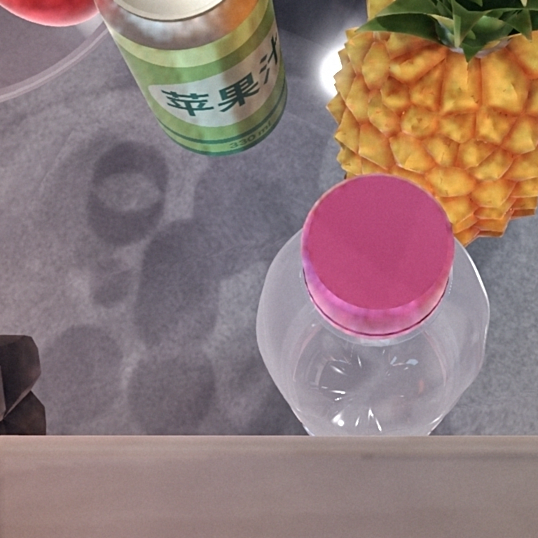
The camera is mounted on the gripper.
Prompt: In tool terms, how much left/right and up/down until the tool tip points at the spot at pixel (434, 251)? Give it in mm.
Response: 17 right, 5 up

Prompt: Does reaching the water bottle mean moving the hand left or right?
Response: right

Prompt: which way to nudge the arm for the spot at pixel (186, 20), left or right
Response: left

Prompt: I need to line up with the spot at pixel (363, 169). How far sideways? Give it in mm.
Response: 4 right

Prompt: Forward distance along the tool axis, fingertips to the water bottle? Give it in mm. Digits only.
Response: 62

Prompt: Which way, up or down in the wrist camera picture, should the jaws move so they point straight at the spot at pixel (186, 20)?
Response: up

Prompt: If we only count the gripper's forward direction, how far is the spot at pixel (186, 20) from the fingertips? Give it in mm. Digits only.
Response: 211

